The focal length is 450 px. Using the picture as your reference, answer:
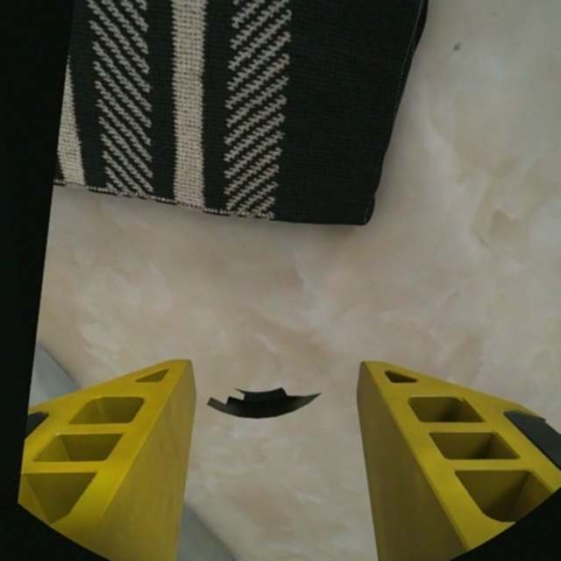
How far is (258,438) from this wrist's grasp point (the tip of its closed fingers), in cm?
14.8

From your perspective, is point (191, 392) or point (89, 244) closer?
point (191, 392)

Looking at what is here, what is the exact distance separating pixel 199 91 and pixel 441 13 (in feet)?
0.250

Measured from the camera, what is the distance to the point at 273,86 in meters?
0.141

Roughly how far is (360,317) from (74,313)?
136 millimetres

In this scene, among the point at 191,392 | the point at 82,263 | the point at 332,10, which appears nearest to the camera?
the point at 191,392

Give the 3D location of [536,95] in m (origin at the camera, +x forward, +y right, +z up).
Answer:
(0.139, 0.078, 0.057)

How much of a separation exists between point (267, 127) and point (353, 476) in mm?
194

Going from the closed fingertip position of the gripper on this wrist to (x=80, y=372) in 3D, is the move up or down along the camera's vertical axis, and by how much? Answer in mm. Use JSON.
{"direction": "down", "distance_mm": 25}

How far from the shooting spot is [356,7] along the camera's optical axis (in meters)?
0.125

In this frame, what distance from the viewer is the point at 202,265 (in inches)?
7.52

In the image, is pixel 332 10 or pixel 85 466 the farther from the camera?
pixel 332 10

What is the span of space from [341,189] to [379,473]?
9.4 cm

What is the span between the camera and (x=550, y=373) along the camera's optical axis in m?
0.193

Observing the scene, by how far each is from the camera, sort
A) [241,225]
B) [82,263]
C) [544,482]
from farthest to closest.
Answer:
[82,263], [241,225], [544,482]

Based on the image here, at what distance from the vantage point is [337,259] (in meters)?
0.180

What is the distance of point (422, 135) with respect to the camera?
0.150 metres

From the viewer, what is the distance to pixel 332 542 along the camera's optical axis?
28.8 cm

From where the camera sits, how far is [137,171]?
164 millimetres

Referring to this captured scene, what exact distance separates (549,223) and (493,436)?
113 millimetres

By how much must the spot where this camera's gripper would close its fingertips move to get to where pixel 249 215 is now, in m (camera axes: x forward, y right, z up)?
(0.054, -0.011, 0.048)

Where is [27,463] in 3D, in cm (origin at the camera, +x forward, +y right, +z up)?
(6.6, -3.7, -2.7)

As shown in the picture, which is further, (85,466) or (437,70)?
(437,70)

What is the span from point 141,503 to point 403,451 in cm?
4.2

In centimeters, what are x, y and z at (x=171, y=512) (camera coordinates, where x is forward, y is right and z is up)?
(8.9, -2.2, -4.6)

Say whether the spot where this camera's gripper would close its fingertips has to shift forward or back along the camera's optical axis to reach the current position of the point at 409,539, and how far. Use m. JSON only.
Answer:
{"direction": "back", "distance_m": 0.041}

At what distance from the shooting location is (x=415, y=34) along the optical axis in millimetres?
128
